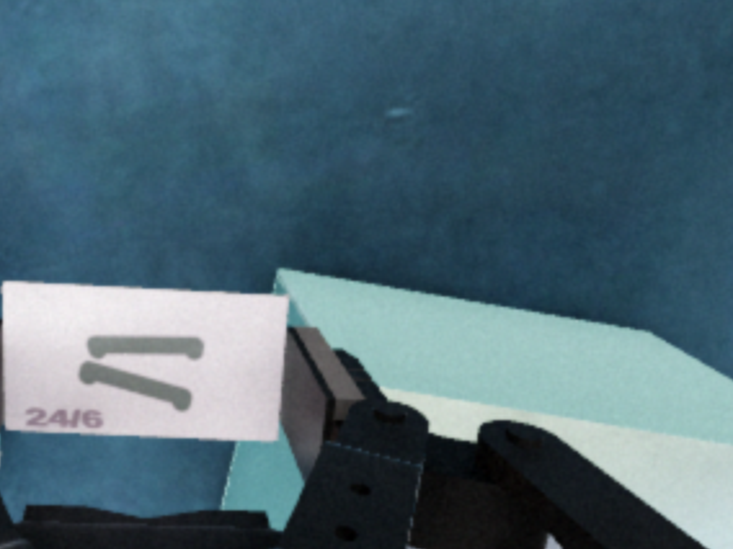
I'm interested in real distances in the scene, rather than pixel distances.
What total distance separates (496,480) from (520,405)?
0.114 metres

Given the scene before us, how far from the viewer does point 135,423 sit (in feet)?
0.442

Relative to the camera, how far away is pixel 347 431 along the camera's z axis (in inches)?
4.21

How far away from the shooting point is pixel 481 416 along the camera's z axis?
0.215 m

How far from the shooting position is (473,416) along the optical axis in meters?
0.215

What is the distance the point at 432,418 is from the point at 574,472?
0.343ft

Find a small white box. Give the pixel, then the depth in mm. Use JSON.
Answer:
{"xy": [101, 346], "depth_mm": 128}

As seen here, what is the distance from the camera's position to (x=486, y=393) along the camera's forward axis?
22.3 centimetres

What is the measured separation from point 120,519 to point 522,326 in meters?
0.238

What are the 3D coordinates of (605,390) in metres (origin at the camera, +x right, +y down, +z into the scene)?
(0.068, 0.038, 0.257)

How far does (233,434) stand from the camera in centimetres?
14.2

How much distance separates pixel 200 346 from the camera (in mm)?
134

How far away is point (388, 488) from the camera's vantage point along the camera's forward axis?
0.086 meters

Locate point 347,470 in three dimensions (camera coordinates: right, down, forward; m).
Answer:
(-0.004, 0.025, 0.087)
